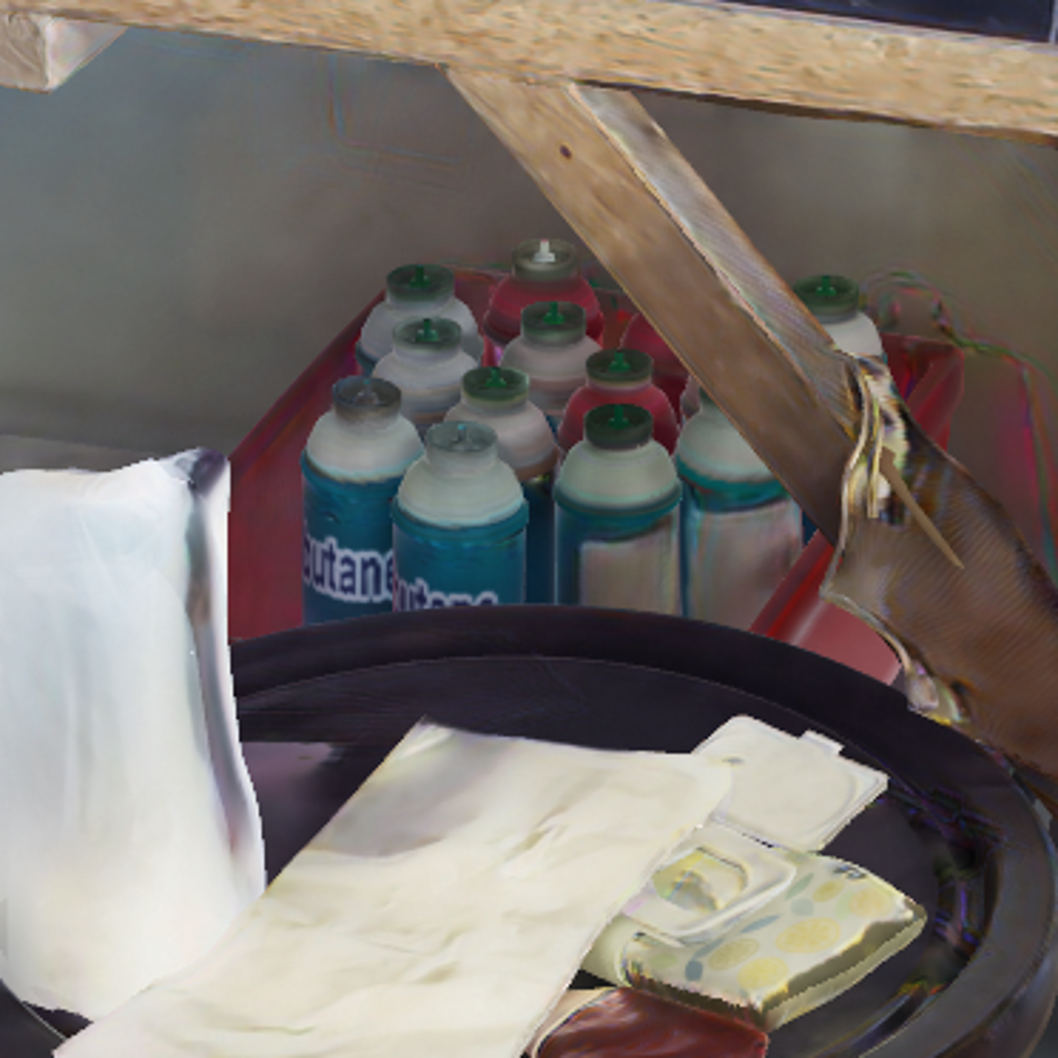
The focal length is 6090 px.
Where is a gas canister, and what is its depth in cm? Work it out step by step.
Position in the image: (612, 482)
Opposite edges: (554, 506), (679, 510)
Size in the image = √((679 − 554)² + (510 − 506)²) = 125 px
Real size ≈ 6.1 cm
Depth = focal length × real size ÷ size in the image = 6090 × 6.1 ÷ 125 = 297.2 cm
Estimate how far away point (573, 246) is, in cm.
315.8
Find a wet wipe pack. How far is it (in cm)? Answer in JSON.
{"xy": [723, 911], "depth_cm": 248.2}
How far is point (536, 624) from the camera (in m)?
2.77
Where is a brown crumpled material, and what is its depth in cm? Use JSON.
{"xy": [1008, 621], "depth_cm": 263.9}
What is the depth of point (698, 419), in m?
3.01
